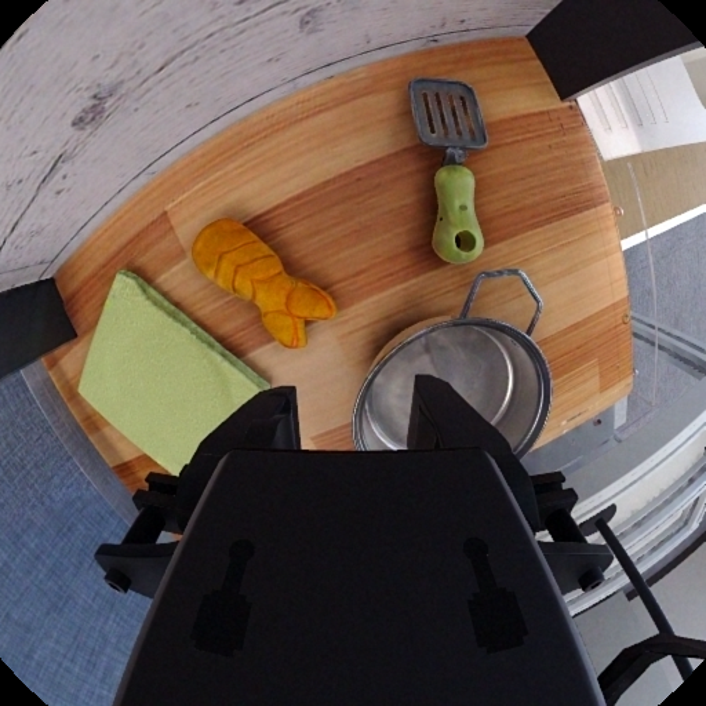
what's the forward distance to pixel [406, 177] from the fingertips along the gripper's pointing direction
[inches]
Estimated 2.7in.
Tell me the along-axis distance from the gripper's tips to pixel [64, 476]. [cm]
5.4cm or so.
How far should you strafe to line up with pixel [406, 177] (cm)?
Should be 2.4cm right.
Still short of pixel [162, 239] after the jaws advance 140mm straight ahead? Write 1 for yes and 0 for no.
0
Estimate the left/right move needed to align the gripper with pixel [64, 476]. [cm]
Close to 26.3cm left.
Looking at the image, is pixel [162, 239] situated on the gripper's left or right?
Going by the photo, left.
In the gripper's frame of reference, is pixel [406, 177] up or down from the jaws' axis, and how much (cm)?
It's 8.6cm up.
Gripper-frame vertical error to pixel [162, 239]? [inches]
Go 2.5in up.
